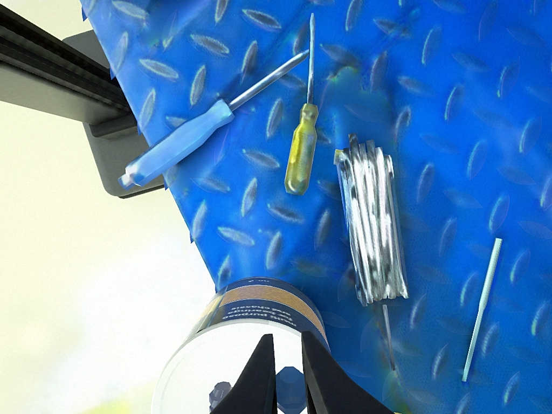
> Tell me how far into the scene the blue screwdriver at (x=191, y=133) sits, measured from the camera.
Maybe 24.5 cm.
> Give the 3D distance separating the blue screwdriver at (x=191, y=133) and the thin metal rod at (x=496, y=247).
Around 24.4 cm, point to point.
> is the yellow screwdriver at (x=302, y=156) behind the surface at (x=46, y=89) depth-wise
no
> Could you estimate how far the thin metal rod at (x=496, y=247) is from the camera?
26.6 cm or so.
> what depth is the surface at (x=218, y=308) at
I'd say 21.6 cm.
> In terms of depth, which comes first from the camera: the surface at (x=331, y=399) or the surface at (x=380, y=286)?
That's the surface at (x=331, y=399).
